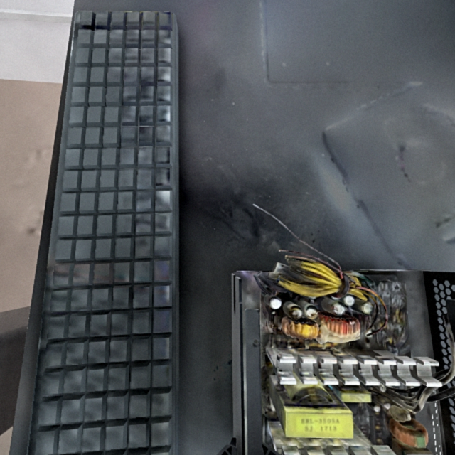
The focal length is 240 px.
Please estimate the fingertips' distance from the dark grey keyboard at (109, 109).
258mm.

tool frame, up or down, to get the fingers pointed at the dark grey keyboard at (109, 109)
Up.

